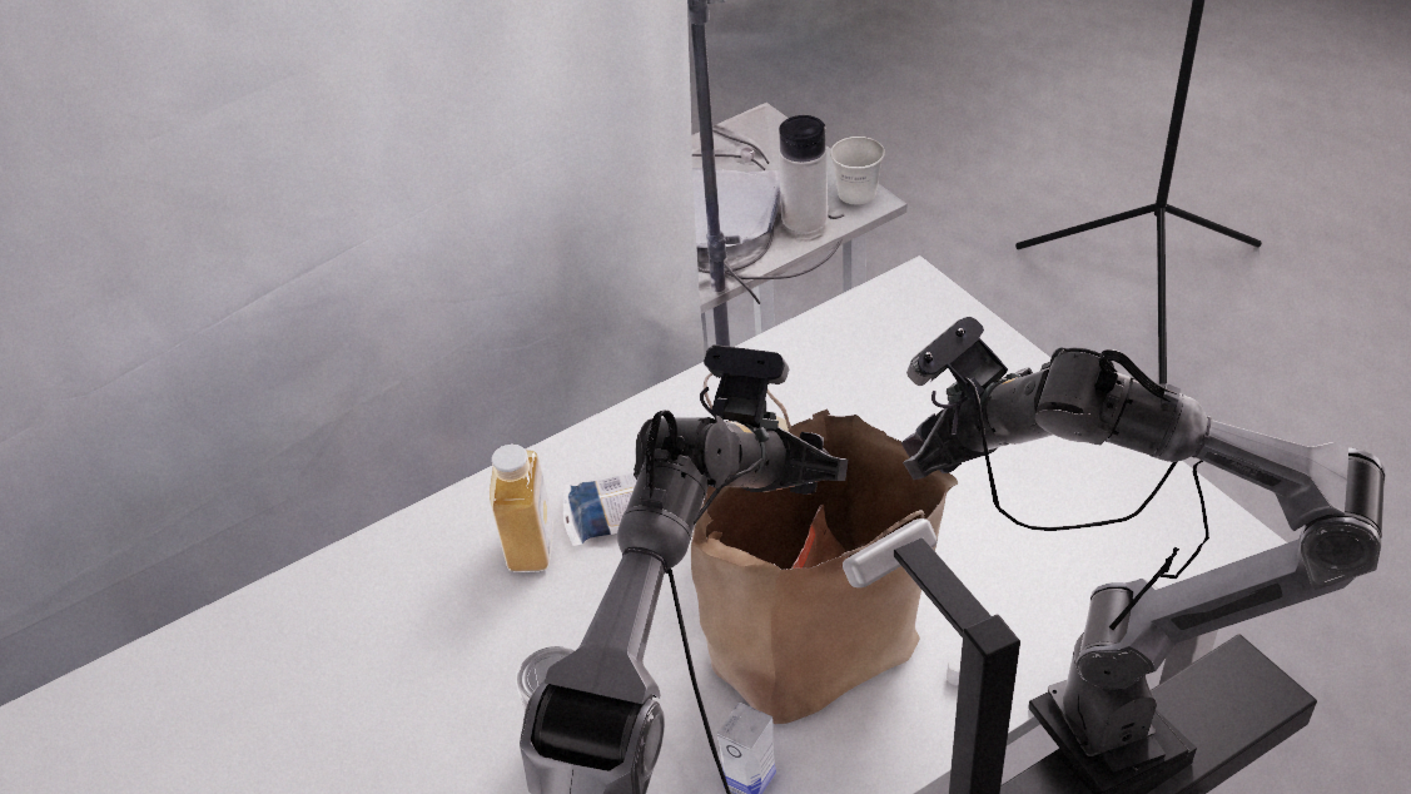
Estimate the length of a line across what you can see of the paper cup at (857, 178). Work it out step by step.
Real span ~ 10.9 cm
Opposite edges: (857, 136), (857, 204)
Span in the image = 204 - 136 = 68 px
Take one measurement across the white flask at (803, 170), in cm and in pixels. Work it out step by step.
Real span ~ 18.1 cm
Opposite edges: (803, 115), (803, 231)
Span in the image = 231 - 115 = 116 px
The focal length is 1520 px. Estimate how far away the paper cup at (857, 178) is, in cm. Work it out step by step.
Distance = focal length * real span / span in the image = 1520 * 10.9 / 68 = 243.6 cm
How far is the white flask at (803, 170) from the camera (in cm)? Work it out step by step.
Distance = focal length * real span / span in the image = 1520 * 18.1 / 116 = 237.2 cm
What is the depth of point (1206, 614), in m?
1.426
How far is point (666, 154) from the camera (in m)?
2.120
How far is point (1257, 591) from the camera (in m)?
1.382
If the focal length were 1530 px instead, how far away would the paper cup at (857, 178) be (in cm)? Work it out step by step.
Distance = focal length * real span / span in the image = 1530 * 10.9 / 68 = 245.2 cm
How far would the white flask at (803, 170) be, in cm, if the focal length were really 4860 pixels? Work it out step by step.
Distance = focal length * real span / span in the image = 4860 * 18.1 / 116 = 758.3 cm
